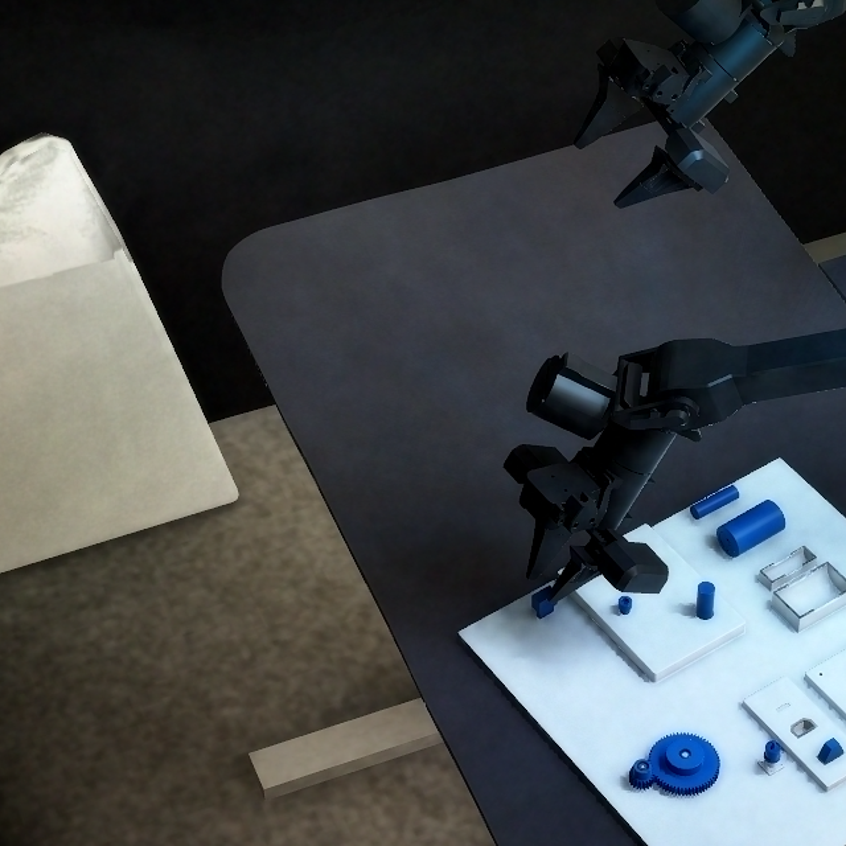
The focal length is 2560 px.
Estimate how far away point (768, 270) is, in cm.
270.2
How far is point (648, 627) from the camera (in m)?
2.346
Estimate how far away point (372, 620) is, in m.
3.526
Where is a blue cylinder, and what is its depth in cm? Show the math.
Pixel: (762, 514)
Endpoints: (720, 546), (781, 511)
Size in the image = √((781 - 720)² + (546 - 511)²) = 70 px
True size ≈ 6.5 cm
Distance = focal length · true size / size in the image = 2560 · 6.5 / 70 = 237.7 cm
